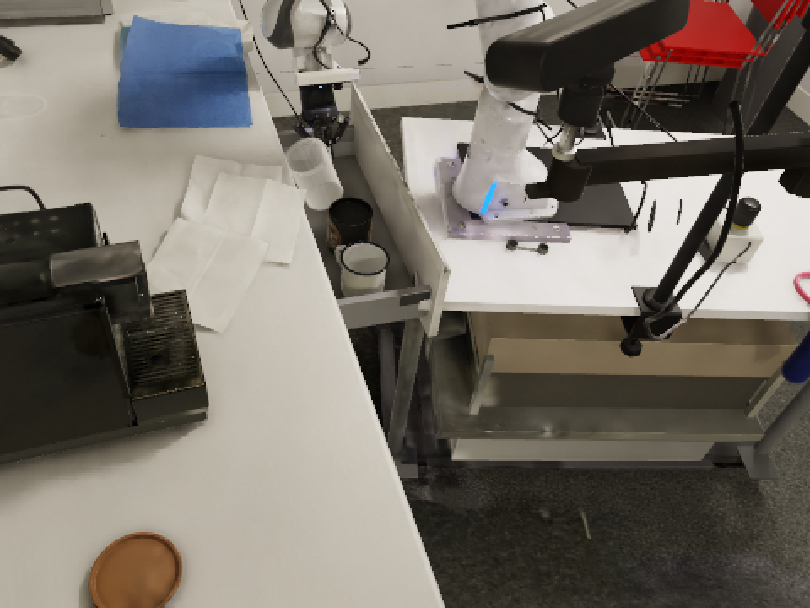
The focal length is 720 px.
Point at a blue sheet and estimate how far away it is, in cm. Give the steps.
Position in the image: (189, 63)
Endpoints: (119, 71), (246, 71)
Apparent size = 246 - 119 = 127 px
Actual size ~ 25.4 cm
Depth = focal length * actual size / apparent size = 720 * 25.4 / 127 = 144.0 cm
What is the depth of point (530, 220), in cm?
149.3
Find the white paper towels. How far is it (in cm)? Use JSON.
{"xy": [196, 208], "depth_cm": 120.1}
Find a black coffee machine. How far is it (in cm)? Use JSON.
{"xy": [4, 313], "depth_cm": 71.2}
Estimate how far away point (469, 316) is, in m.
1.721
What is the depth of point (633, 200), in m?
1.604
